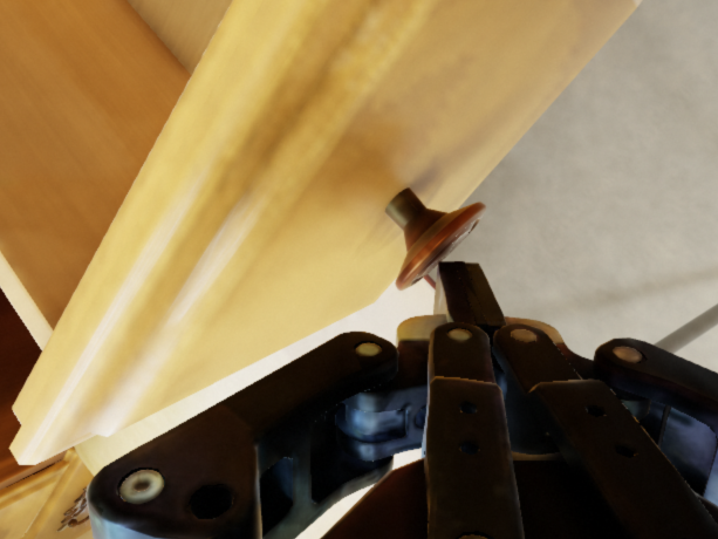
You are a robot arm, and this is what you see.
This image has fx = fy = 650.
Taking depth into account, what's the distance between the point at 674,507 and the point at 11,9?
(1) 27.0 centimetres (2) 13.6 centimetres (3) 6.8 centimetres
-> (1)
The point at 429,374 vs the point at 11,9: is the first one farther from the camera?
(1) No (2) Yes
-> (1)
Is the point at 674,507 less than 17 centimetres out from the lens?
(1) Yes (2) No
-> (1)
Is the gap between the camera and the point at 244,413 smaller than 17 centimetres?
(1) Yes (2) No
-> (1)
Which object, the point at 166,443 or the point at 579,61, has more distance to the camera?
(1) the point at 579,61 (2) the point at 166,443
-> (1)
How much distance lies between the point at 429,374 and the point at 123,387, point to point?
(1) 5.1 centimetres (2) 7.7 centimetres
-> (2)
How far is the point at 123,387 from me, looking through this camera?
(1) 24.5 centimetres (2) 9.4 centimetres (3) 15.2 centimetres (4) 5.8 centimetres
-> (3)
